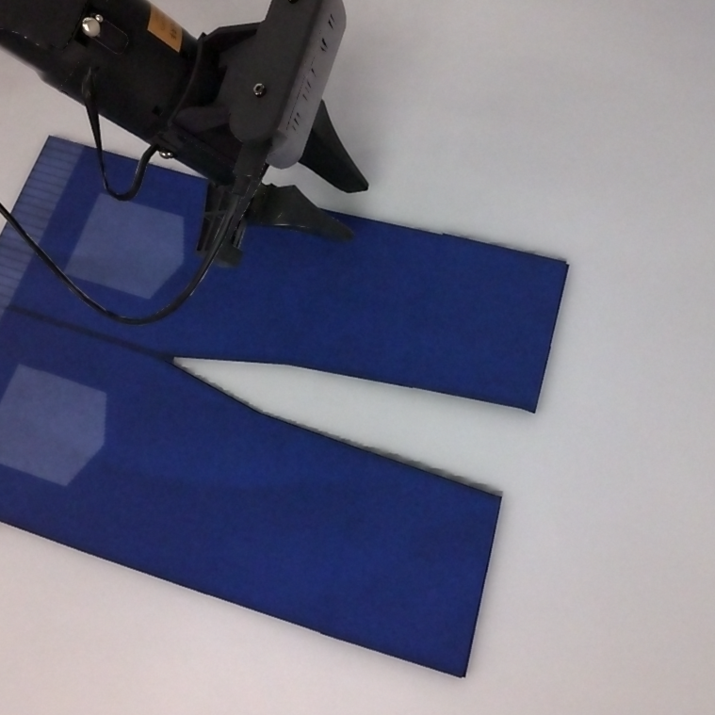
Euclidean distance the point at 694,426 to the point at 590,107 (centimetres):
24.7
Euclidean distance the point at 284,546 to the point at 692,191 (centimetres):
38.2
Euclidean distance the point at 458,644 to the point at 61,461 (centimetres):
28.3
estimated depth of the point at 590,107 (centimetres):
43.4
the point at 458,644-the point at 692,191 closer to camera:
point at 458,644
